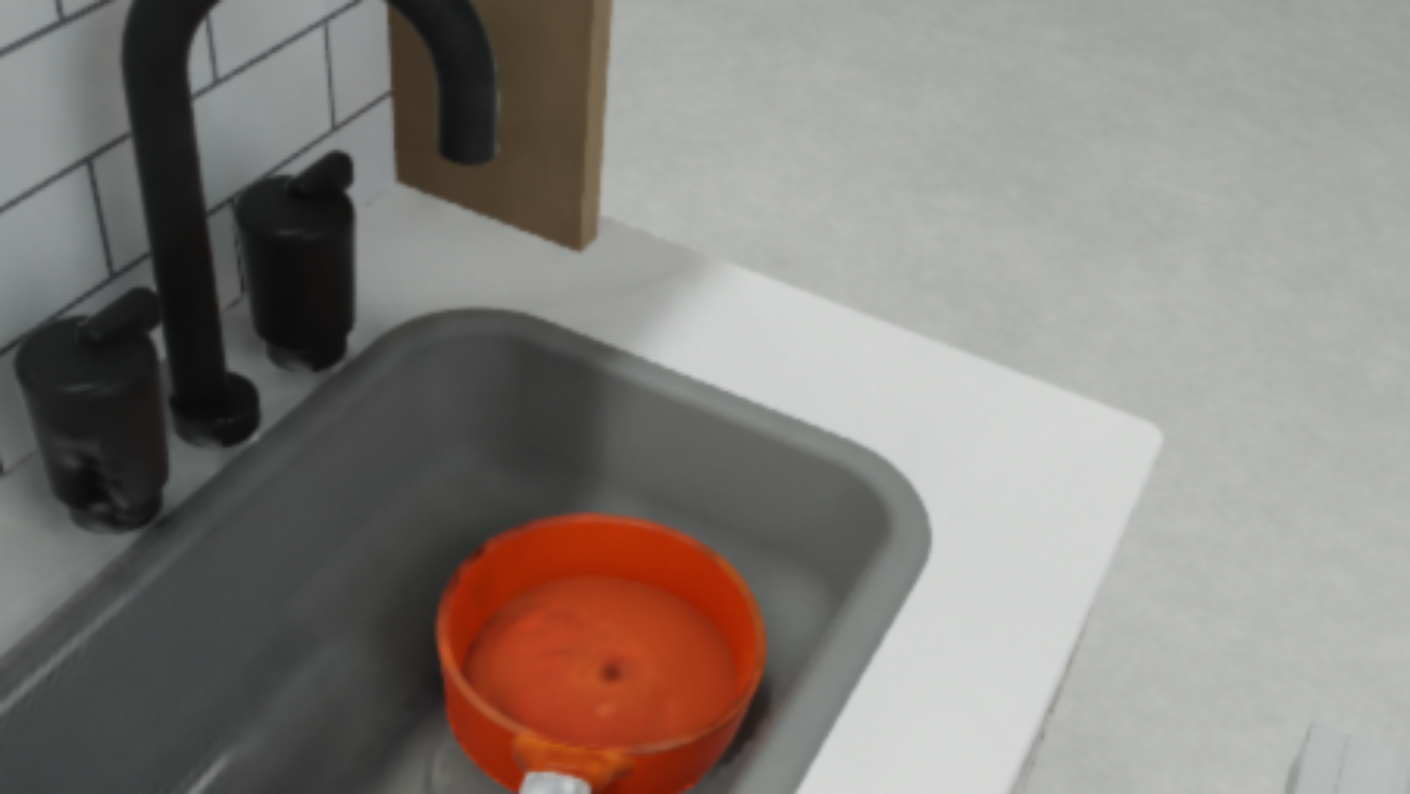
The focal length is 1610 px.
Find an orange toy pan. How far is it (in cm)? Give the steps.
Position in the image: (598, 626)
Endpoints: (465, 753), (740, 721)
Size in pixels = sqrt((740 - 465)^2 + (753 - 721)^2) = 277 px
True size ≈ 7.4 cm
Distance from the camera = focal length * true size / size in pixels = 1610 * 7.4 / 277 = 43.0 cm
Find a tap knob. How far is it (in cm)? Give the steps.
Position in the image: (282, 292)
Endpoints: (291, 175), (302, 349)
Size in pixels = sqrt((302 - 291)^2 + (349 - 175)^2) = 174 px
True size ≈ 4.9 cm
Distance from the camera = focal length * true size / size in pixels = 1610 * 4.9 / 174 = 45.3 cm
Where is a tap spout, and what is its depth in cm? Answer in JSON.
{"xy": [186, 1], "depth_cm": 36.1}
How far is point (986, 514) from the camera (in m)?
0.470
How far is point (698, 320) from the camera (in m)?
0.518
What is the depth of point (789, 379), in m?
0.502
